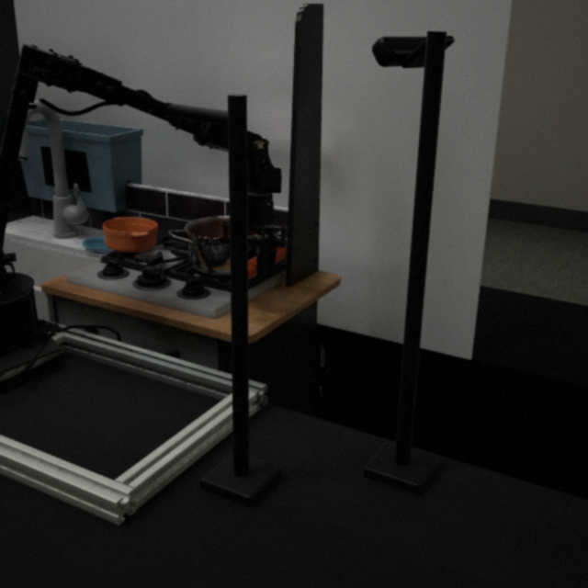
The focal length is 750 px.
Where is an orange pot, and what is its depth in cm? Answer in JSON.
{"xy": [121, 239], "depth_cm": 121.1}
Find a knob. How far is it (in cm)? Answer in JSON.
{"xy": [147, 277], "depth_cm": 114.0}
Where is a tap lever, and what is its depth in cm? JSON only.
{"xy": [75, 217], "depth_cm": 136.5}
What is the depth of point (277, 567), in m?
0.632
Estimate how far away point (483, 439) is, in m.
1.411
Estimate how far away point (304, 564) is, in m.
0.635
